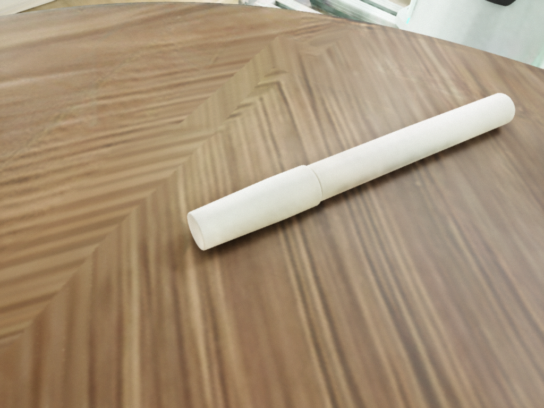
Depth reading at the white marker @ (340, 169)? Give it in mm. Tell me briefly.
181 mm or so.
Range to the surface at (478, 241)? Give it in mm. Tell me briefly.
Approximately 183 mm.
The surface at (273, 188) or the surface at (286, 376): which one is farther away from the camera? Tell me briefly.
The more distant is the surface at (273, 188).
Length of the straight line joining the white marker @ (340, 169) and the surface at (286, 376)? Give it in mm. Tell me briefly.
The distance is about 74 mm.
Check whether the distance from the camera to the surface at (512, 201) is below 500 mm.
yep
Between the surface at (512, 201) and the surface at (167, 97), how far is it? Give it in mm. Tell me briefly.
About 148 mm apart.
